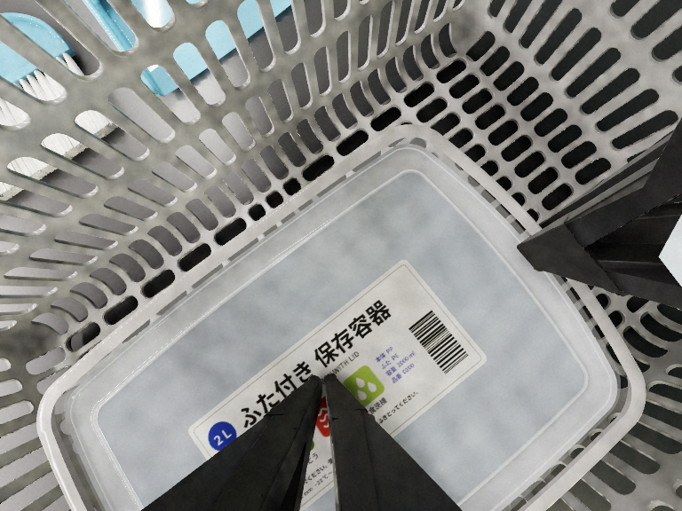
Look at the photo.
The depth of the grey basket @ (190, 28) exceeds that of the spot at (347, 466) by 5cm.
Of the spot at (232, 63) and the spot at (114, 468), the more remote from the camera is the spot at (232, 63).
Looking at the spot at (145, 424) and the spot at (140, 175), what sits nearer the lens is the spot at (145, 424).
